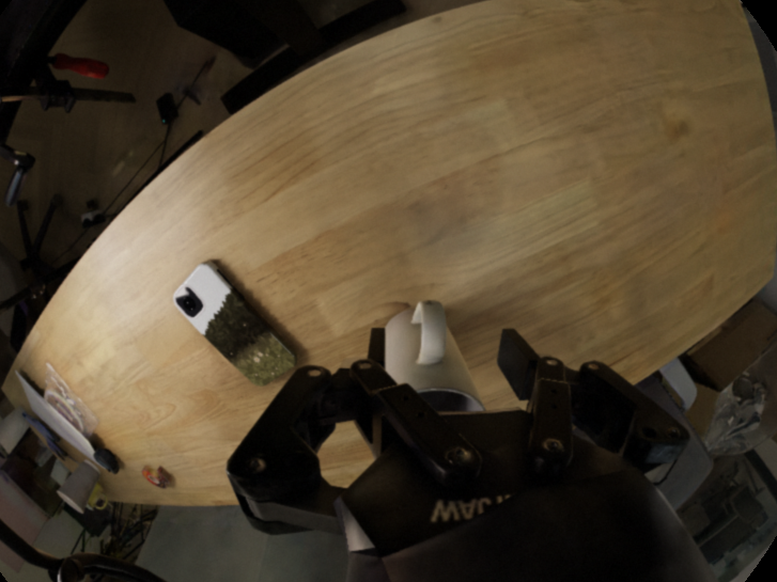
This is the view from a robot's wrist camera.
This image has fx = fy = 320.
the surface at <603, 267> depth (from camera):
29 centimetres.
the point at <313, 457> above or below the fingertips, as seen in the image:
Below.
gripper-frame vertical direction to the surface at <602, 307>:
Down.
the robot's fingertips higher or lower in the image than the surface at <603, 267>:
Lower.
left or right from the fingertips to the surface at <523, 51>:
Right.
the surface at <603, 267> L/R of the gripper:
Right.
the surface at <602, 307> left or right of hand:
Right.
